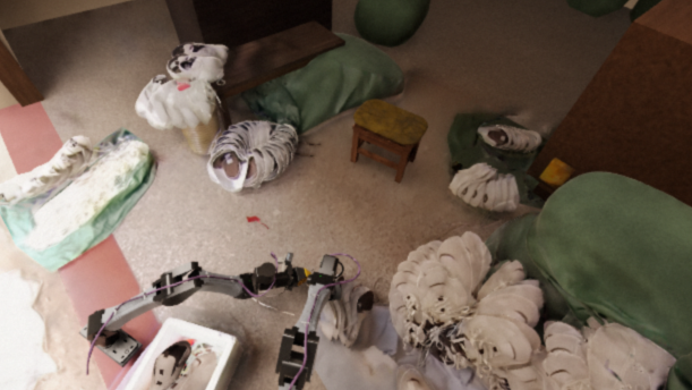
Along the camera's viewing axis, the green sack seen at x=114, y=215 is 1.57 m out.
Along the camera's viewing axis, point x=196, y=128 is 1.68 m out.
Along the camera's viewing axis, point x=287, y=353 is 0.86 m out.
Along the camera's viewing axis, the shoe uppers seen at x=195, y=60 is 1.54 m out.
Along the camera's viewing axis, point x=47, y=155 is 1.78 m out.
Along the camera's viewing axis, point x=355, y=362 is 1.26 m out.
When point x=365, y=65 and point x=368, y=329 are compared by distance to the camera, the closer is point x=368, y=329.
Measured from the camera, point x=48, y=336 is 1.29 m away.
